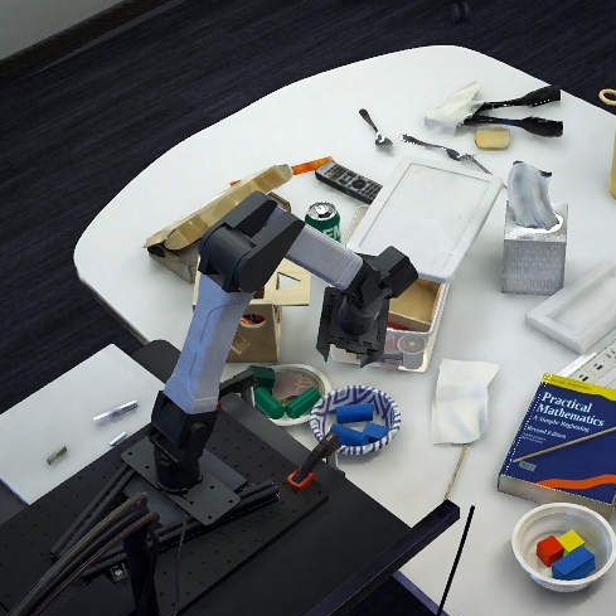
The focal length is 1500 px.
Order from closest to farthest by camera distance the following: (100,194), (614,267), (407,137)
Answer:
(614,267), (407,137), (100,194)

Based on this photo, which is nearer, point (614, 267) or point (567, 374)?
point (567, 374)

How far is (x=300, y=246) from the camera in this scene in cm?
206.9

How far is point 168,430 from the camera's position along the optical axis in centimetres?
210.6

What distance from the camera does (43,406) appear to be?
2359 mm

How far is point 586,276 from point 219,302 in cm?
92.9

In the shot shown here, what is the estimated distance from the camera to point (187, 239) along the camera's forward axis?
8.936 feet

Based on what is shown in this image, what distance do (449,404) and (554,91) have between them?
0.93 metres

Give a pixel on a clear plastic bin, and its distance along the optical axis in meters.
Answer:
(399,345), 2.536 meters

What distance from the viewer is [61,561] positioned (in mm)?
1712

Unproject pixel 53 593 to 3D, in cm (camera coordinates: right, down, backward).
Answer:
(-28.8, 32.4, -169.3)

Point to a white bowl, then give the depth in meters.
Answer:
(582, 522), 2.272 meters

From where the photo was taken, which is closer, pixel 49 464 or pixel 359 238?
pixel 49 464

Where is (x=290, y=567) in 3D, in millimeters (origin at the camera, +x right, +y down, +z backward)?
(-25, 366, -2111)

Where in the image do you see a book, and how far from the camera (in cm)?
[561,476], 233.7 cm

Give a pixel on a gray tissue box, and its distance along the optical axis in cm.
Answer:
(523, 255), 265.6 cm

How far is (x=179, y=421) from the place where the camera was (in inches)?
82.16

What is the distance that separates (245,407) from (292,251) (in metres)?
0.38

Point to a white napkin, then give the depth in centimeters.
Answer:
[452,404], 250.8 centimeters

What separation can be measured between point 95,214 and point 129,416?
1924 mm

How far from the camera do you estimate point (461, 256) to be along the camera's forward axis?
2.62 meters

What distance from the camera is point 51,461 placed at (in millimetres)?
2262

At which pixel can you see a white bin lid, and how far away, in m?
[423,189], 2.776 m
